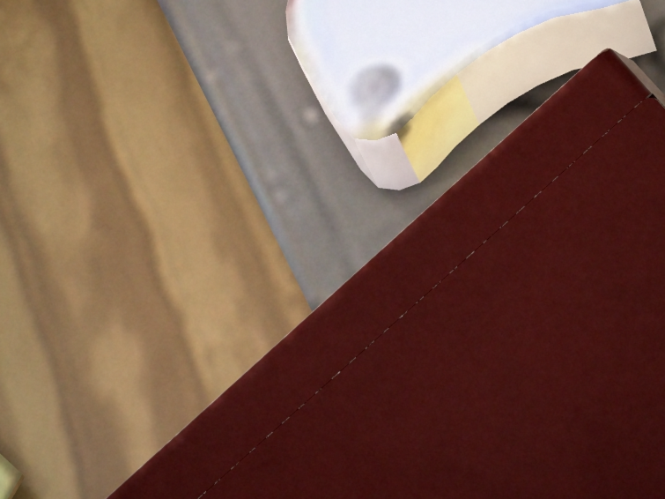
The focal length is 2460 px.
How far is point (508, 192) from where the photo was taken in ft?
0.755

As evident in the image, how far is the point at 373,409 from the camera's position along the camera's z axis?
23.3cm

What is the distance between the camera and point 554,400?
0.230 meters

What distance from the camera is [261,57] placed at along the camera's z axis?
18.48 inches

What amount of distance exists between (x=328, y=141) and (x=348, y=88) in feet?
0.063

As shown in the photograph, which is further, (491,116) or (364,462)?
(491,116)

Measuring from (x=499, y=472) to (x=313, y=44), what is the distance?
22.1 cm

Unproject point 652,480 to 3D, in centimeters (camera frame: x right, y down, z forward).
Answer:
(3.0, 2.2, 22.9)

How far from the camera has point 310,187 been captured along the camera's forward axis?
44.7 centimetres

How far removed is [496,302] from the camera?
0.231 m

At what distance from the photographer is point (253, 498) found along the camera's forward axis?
0.774 ft

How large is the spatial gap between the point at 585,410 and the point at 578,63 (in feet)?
0.710

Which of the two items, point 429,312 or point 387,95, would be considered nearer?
point 429,312

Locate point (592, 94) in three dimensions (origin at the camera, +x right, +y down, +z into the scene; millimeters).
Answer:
(24, -14, 228)

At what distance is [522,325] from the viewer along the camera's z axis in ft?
0.756

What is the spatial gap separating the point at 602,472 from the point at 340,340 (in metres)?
0.028

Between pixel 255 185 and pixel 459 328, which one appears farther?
pixel 255 185

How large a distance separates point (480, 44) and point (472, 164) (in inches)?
0.86

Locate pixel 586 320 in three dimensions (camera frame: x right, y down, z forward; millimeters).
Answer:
(24, 7, 229)

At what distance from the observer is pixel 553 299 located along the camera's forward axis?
0.230 m
